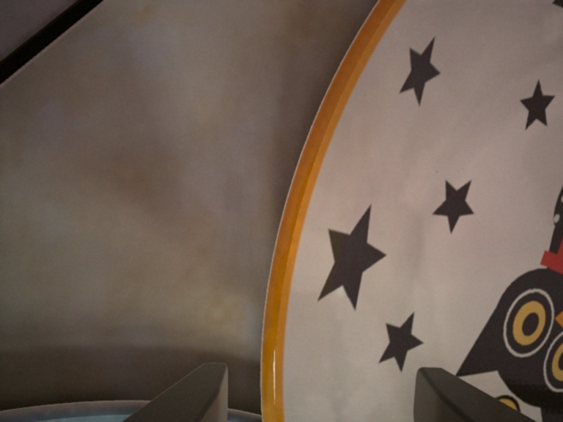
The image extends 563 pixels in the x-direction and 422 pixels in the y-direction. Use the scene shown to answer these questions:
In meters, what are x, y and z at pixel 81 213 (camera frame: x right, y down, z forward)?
(-0.038, 0.000, 0.116)

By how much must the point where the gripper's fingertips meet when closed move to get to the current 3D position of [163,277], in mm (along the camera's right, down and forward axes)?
(-32, -19, 18)

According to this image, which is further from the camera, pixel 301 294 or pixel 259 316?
pixel 259 316

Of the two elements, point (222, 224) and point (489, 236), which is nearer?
point (222, 224)

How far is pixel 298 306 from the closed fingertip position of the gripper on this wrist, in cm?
1.6

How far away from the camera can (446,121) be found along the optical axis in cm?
13.4

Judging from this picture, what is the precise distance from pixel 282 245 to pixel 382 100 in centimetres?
3.5

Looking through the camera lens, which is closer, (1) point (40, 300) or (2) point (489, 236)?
(1) point (40, 300)

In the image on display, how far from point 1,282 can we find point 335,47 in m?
0.08

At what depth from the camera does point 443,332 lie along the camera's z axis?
147mm

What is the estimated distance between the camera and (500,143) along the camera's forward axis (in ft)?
0.48

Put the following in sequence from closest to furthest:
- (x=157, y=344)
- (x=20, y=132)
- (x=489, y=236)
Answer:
(x=20, y=132), (x=157, y=344), (x=489, y=236)

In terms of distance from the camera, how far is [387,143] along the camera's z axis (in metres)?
0.12

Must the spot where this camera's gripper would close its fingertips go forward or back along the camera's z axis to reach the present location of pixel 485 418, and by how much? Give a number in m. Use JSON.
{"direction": "back", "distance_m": 0.026}

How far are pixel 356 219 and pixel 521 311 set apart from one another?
0.218 ft

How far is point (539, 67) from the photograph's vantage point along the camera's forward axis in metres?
0.15

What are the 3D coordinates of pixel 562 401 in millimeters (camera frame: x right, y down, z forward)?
(81, 55, 174)

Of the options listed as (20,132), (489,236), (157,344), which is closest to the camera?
(20,132)

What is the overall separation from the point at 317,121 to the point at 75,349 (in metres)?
0.07

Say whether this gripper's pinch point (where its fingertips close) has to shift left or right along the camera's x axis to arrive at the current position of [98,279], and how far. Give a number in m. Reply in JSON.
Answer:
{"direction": "left", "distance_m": 0.043}

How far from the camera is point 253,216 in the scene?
132 millimetres

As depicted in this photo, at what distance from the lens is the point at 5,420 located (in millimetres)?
104

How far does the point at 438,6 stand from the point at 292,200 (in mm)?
49

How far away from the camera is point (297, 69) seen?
12.9cm

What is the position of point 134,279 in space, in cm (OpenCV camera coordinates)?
(-3.0, 1.4, 12.3)

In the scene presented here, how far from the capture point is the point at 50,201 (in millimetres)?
113

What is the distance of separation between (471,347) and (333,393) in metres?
0.05
